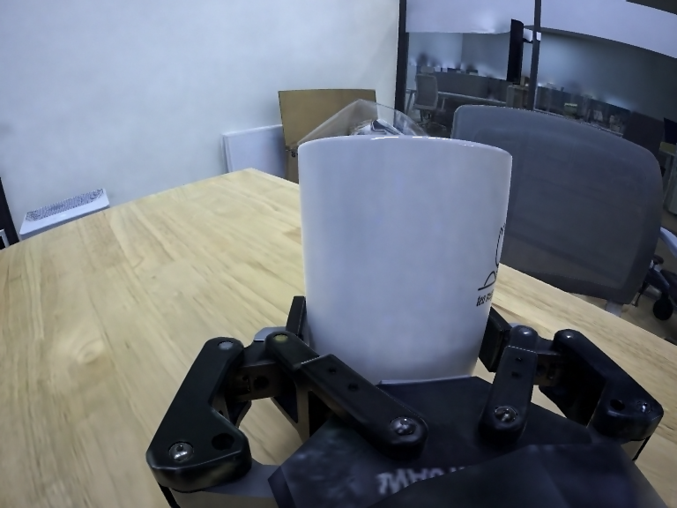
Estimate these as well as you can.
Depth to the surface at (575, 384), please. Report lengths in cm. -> 10.4 centimetres.
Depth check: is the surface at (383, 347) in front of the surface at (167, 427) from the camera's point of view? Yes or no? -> No.
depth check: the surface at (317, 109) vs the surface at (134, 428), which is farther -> The surface at (317, 109).
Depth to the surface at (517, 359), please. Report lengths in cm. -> 9.1 centimetres.
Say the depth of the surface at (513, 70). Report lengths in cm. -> 150.1 centimetres.
